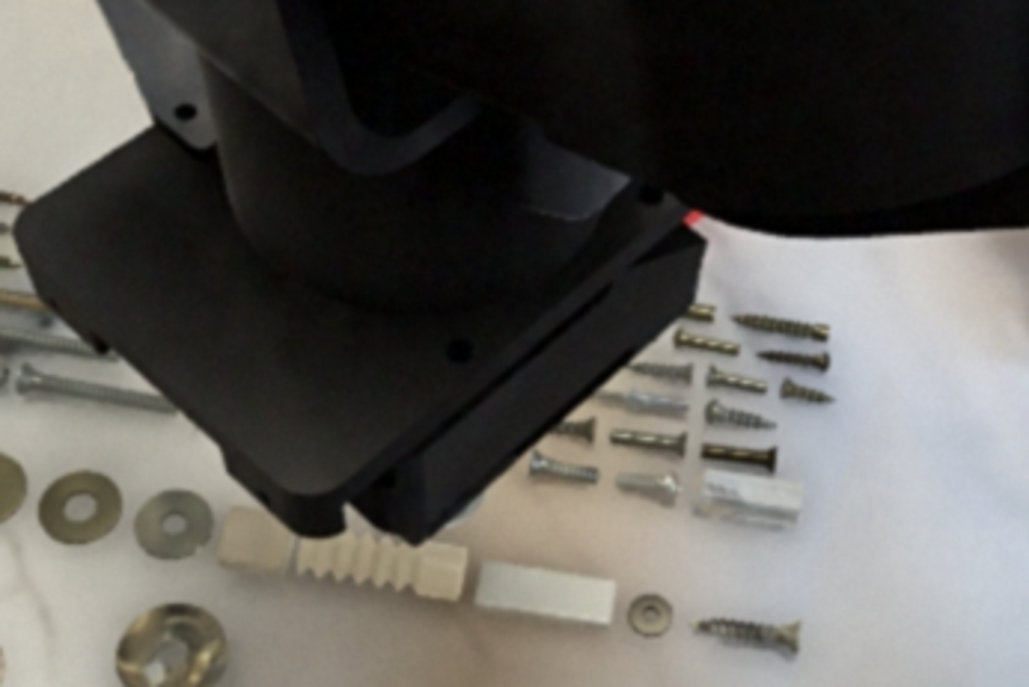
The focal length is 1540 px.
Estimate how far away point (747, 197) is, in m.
0.13
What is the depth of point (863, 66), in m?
0.12
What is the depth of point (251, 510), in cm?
38.0
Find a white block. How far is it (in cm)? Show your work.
Pixel: (593, 593)
Edge pixels: (479, 584), (612, 605)
Apparent size = √((612 − 479)² + (605 − 584)²) = 135 px
Physical size ≈ 3.3 cm
Distance = focal length × physical size / apparent size = 1540 × 3.3 / 135 = 37.6 cm
